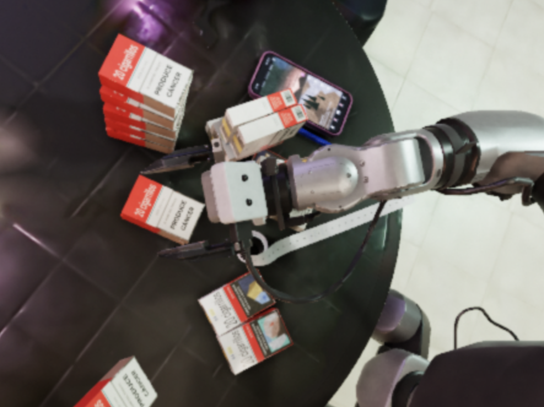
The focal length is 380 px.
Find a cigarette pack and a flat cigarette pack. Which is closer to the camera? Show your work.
Cigarette pack: at (123, 72), depth ≈ 42.0 cm
Flat cigarette pack: at (222, 311), depth ≈ 50.6 cm
Depths: 42.0 < 50.6
Answer: cigarette pack
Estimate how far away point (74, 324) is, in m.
0.487
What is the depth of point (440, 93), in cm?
154.5
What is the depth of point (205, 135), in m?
0.551
